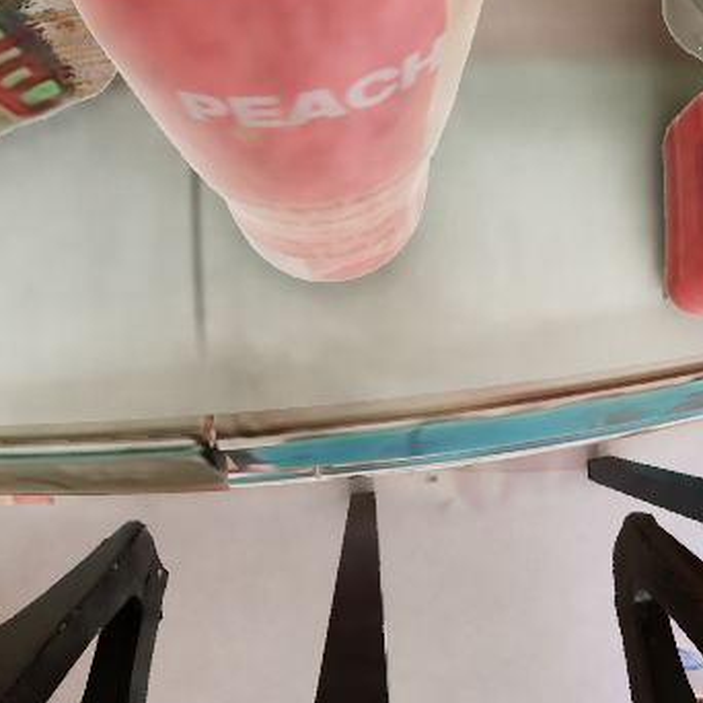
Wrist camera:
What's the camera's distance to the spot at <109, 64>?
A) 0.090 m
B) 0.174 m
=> B)
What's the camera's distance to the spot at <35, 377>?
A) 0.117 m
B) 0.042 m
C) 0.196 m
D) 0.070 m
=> C)
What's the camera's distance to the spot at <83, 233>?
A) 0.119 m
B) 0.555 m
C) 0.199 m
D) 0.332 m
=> C)
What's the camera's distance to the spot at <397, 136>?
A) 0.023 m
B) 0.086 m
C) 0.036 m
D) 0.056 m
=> B)
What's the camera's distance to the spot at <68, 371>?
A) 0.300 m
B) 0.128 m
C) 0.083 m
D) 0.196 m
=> D)
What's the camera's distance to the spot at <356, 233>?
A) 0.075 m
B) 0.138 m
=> B)
